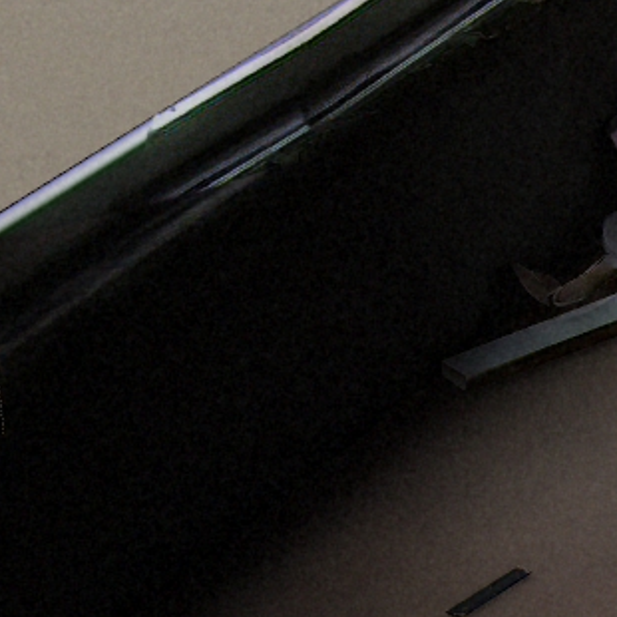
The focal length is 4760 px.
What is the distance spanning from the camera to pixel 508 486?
15.098 ft

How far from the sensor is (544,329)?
4.843 m

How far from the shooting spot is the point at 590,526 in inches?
178.12

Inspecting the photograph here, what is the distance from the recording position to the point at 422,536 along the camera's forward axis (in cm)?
452.9

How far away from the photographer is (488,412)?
473.5 centimetres

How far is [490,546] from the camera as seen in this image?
14.777ft

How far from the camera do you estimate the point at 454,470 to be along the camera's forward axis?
4.637 m

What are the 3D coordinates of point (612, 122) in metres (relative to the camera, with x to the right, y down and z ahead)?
(0.319, -0.195, 4.997)

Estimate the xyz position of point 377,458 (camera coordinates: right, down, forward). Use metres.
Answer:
(0.067, 0.147, 4.668)

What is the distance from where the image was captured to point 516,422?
15.462 ft
